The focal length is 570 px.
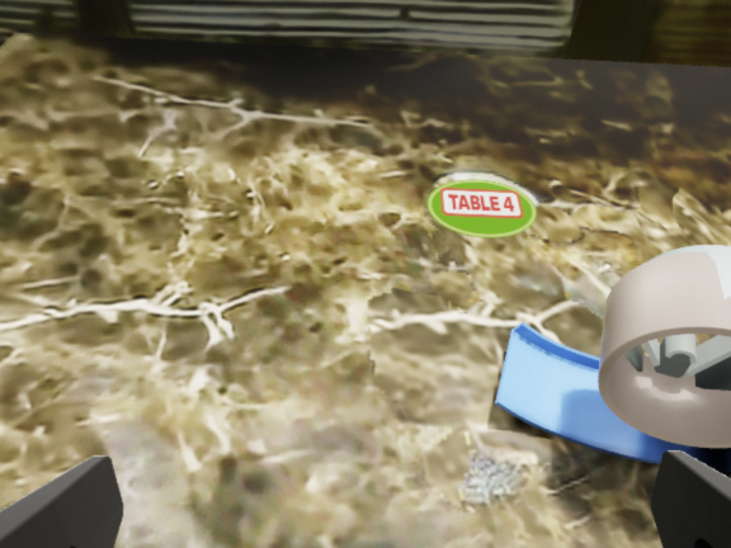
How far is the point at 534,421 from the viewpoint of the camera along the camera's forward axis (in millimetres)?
297

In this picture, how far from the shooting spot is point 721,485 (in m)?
0.086

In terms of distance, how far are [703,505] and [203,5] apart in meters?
0.668

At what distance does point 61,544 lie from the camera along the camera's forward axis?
0.089 meters

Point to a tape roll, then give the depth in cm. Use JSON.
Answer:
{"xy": [670, 294], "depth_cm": 23.5}

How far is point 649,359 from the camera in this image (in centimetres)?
29.8

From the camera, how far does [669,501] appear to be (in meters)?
0.100

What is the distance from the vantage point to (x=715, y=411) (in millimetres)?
270

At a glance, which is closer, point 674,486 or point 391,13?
point 674,486

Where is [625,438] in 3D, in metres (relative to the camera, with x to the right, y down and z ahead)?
(0.137, 0.086, 0.294)

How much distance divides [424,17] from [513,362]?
473 mm

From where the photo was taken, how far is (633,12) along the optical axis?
0.762 metres

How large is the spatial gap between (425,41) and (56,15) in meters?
0.417

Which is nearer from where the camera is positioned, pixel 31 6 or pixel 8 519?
pixel 8 519

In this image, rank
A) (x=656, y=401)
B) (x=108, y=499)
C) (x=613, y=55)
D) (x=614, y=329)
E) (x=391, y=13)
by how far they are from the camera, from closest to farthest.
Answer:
(x=108, y=499) < (x=614, y=329) < (x=656, y=401) < (x=391, y=13) < (x=613, y=55)

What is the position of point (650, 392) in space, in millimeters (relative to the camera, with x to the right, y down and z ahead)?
(145, 60, 284)

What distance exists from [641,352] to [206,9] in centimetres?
56.5

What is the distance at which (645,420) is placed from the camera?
0.893 ft
